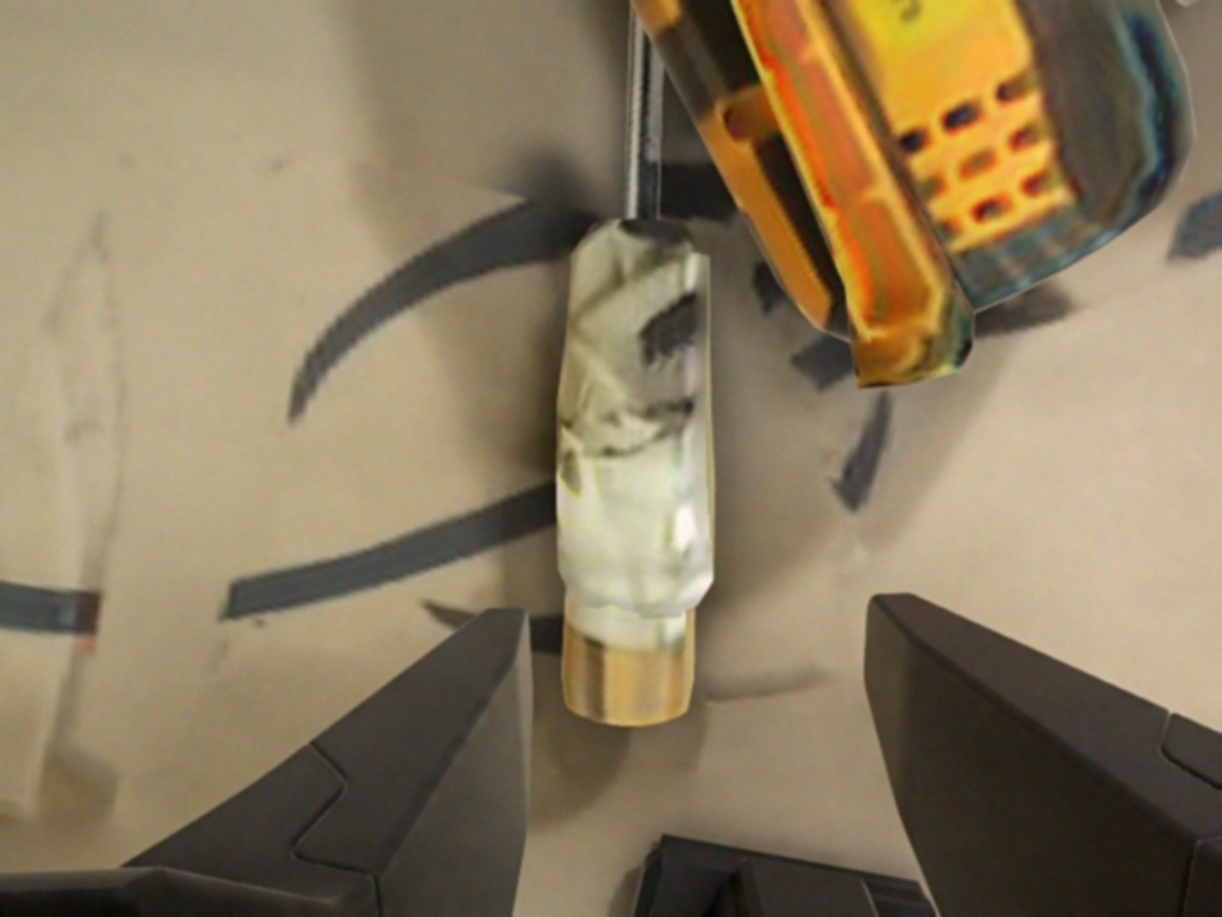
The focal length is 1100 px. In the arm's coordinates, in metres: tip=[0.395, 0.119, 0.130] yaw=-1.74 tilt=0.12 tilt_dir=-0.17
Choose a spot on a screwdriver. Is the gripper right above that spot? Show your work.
Screwdriver: pixel (648, 487)
Where the gripper would land: (652, 465)
Error right in the picture ≈ 0.000 m
Error up in the picture ≈ -0.003 m
Picture right, in the arm's axes = (cos(yaw), sin(yaw)) = (cos(-1.74), sin(-1.74)) = (-0.168, -0.986)
Picture up, in the arm's axes = (-sin(yaw), cos(yaw)) = (0.986, -0.168)
Move = error right · picture right + error up · picture up = 0.000 · (-0.168, -0.986) + (-0.003) · (0.986, -0.168) = (-0.003, 0.001) m
New position = tip + move = (0.395, 0.119) + (-0.003, 0.001) = (0.392, 0.120) m
Distance to move = √((-0.003)² + 0.001²) = 0.003 m
Lined up (within 0.02 m)? 0.003 < 0.02, so yes
